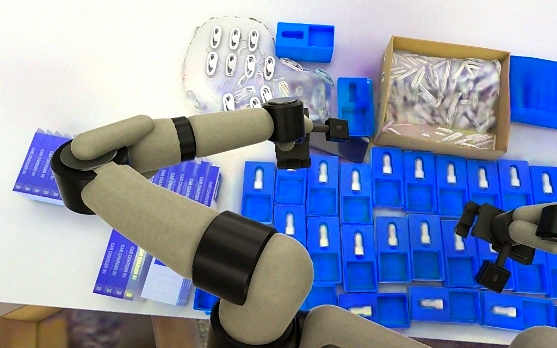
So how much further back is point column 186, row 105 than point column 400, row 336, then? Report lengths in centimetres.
about 73.2 cm
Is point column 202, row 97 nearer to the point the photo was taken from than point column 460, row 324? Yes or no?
no
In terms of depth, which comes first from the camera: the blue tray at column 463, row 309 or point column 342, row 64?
the blue tray at column 463, row 309
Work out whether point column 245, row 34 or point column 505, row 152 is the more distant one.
point column 245, row 34
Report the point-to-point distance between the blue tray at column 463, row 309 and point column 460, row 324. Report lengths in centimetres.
about 3.6 cm
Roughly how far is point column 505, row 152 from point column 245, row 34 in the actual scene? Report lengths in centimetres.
about 77.4 cm
